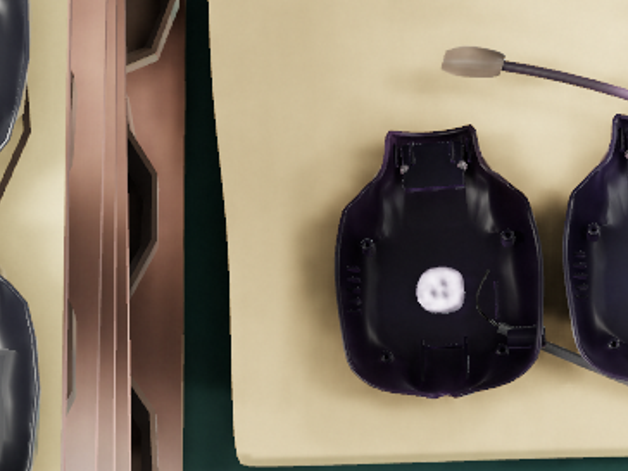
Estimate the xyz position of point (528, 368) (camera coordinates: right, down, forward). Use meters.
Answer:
(0.095, 0.059, 0.797)

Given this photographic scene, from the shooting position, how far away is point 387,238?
0.840m

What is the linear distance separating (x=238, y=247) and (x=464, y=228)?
10.8 cm

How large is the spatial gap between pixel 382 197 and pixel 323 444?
11.8 centimetres

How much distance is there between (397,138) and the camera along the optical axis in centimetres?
84.0

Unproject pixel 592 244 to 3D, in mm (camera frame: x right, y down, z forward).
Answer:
(128, 4, 826)

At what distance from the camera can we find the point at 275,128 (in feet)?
2.840

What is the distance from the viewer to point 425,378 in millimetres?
820

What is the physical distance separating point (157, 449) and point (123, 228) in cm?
11.3

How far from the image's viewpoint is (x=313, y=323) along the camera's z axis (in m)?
0.843

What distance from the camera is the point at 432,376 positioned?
0.819 meters

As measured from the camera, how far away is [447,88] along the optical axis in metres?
0.860

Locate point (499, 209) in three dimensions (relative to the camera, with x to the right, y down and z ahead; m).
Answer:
(0.086, -0.012, 0.830)

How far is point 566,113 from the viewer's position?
2.790ft

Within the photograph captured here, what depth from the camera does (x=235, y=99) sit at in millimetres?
871

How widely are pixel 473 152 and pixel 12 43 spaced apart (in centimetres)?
23.6

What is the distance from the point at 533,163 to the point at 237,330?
0.161m

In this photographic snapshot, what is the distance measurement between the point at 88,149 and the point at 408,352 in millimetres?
178
